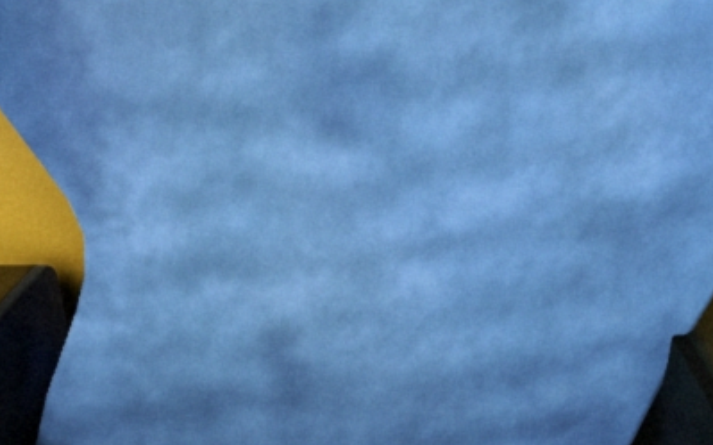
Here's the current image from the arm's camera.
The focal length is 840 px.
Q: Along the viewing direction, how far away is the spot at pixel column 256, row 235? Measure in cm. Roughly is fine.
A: 7 centimetres, roughly.
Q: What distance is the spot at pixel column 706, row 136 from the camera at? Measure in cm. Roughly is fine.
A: Roughly 7 centimetres.
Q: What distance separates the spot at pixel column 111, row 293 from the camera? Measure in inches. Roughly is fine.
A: Its depth is about 3 inches.
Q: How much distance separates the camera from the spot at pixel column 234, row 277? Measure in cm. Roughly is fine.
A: That's 7 centimetres.
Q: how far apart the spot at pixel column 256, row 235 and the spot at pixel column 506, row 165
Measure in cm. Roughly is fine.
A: ~2 centimetres
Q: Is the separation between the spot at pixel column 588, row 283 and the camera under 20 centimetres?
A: yes
